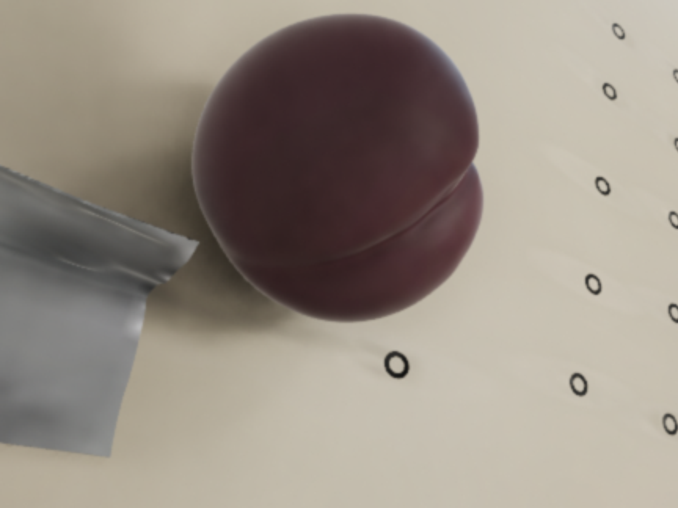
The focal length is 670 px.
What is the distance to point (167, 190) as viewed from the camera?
134 mm

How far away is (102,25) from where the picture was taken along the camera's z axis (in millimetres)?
136

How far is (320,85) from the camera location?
0.10 m

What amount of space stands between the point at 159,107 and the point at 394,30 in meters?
0.06

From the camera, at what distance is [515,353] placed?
0.17 m

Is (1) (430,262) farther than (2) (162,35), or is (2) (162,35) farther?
(2) (162,35)

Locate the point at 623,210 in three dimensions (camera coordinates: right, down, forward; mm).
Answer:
(89, -14, 211)

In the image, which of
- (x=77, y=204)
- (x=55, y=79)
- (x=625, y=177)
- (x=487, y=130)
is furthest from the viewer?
(x=625, y=177)

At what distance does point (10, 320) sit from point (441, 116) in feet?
0.26

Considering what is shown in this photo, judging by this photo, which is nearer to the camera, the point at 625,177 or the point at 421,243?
the point at 421,243

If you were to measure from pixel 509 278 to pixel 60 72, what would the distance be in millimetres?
118

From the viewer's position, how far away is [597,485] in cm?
17.4

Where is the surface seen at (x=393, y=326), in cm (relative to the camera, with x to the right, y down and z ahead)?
(1.2, 1.7, 15.4)

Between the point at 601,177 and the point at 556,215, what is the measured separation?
0.03 m

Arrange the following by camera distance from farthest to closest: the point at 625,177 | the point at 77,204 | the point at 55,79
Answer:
the point at 625,177
the point at 55,79
the point at 77,204

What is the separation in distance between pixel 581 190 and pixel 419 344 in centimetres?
8.2

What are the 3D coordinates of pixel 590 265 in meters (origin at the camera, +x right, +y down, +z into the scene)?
(0.073, 0.003, 0.196)

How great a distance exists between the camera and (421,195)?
10.2 cm

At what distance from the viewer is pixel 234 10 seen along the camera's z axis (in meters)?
0.15

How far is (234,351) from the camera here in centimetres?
13.3

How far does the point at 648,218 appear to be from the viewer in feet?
0.71

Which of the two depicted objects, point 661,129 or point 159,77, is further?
point 661,129

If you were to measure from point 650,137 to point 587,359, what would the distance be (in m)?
0.09
